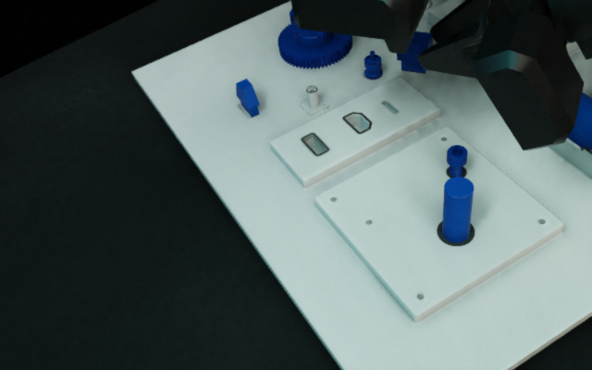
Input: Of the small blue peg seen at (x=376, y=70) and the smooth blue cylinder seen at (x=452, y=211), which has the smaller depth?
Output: the smooth blue cylinder
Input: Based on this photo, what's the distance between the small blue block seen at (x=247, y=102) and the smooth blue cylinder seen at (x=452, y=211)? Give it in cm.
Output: around 19.1 cm
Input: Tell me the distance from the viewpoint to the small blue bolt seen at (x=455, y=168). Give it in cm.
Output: around 42.2 cm
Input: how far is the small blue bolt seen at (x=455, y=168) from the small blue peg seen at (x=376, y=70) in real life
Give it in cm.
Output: around 12.6 cm
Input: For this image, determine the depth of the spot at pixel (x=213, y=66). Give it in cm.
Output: around 55.8 cm
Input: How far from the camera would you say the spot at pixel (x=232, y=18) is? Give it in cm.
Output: around 61.5 cm
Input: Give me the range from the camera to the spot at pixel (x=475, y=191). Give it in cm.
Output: around 41.7 cm
